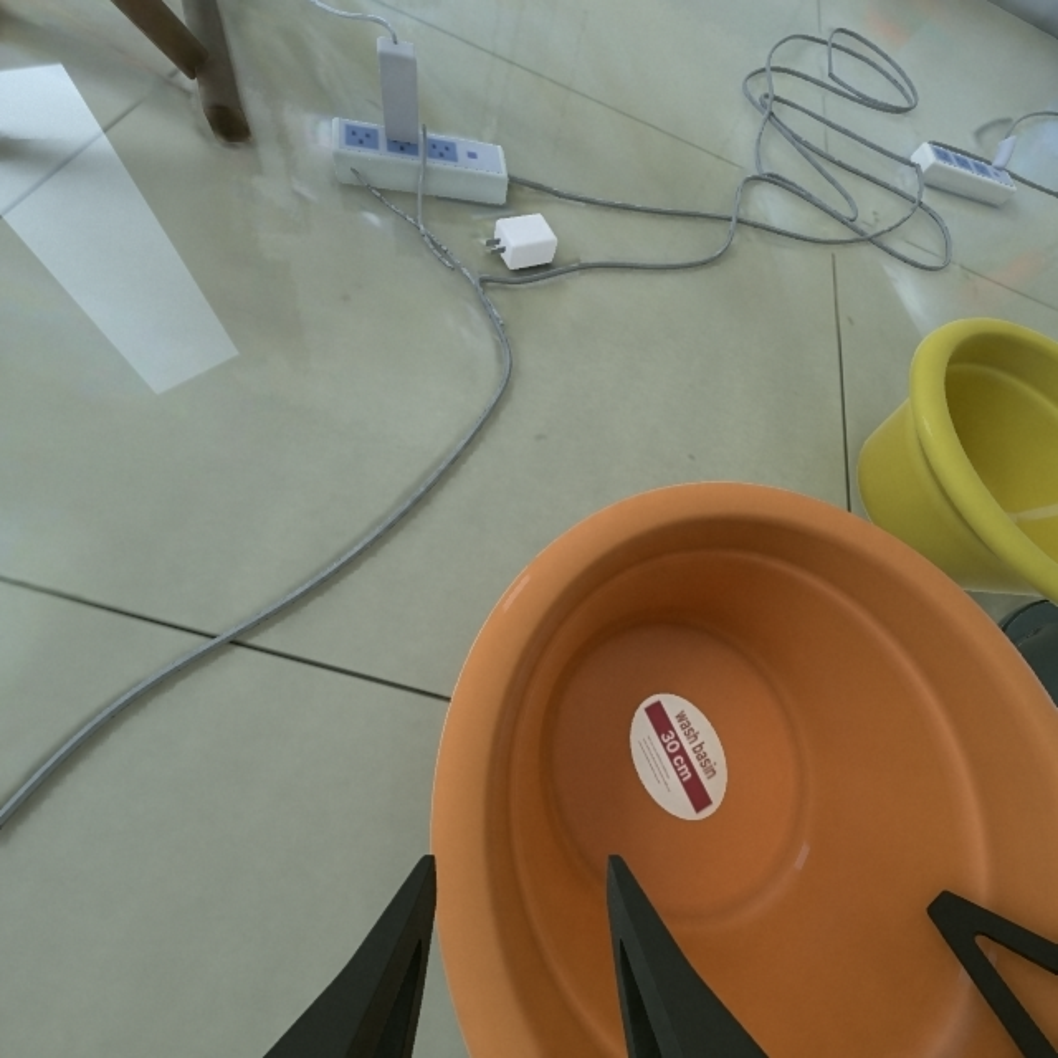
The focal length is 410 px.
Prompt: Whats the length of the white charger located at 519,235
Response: about 2.7 inches

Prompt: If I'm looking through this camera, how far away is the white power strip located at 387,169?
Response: about 16.5 inches

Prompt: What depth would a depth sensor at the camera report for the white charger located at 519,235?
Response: about 16.5 inches

